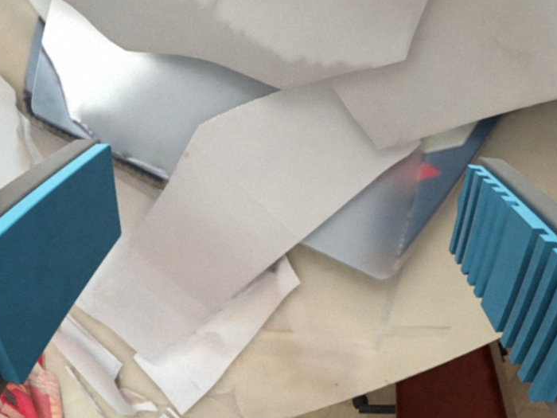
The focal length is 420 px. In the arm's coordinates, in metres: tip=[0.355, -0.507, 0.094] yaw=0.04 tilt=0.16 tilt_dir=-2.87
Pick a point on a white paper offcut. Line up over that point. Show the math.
White paper offcut: at (245, 151)
Where the gripper would land: (325, 102)
Gap right in the image ≈ -0.033 m
Gap up in the image ≈ -0.025 m
Image right, in the arm's axes = (cos(yaw), sin(yaw)) = (cos(0.04), sin(0.04)) = (0.999, 0.040)
Image up, in the arm's axes = (-sin(yaw), cos(yaw)) = (-0.040, 0.999)
Move = gap right × image right + gap up × image up = -0.033 × (0.999, 0.040) + (-0.025) × (-0.040, 0.999) = (-0.032, -0.026) m
New position = tip + move = (0.355, -0.507) + (-0.032, -0.026) = (0.323, -0.533) m
Length of the move = √((-0.032)² + (-0.026)²) = 0.041 m
Already lined up (within 0.02 m)? 0.041 ≥ 0.02, so no
